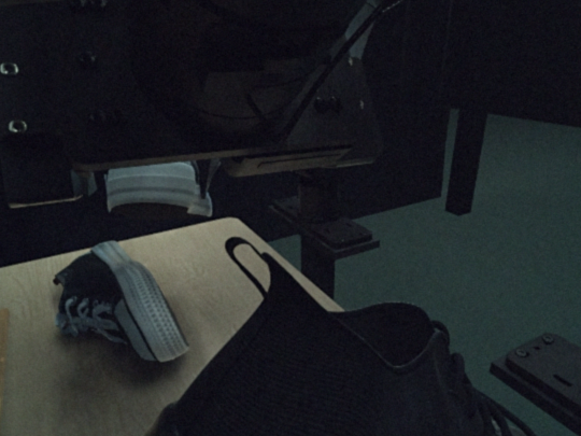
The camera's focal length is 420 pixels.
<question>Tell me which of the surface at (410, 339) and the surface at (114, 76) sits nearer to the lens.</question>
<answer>surface at (114, 76)</answer>
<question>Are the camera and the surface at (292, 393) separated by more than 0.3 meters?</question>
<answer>no</answer>
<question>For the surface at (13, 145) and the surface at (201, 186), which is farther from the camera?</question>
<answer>surface at (201, 186)</answer>
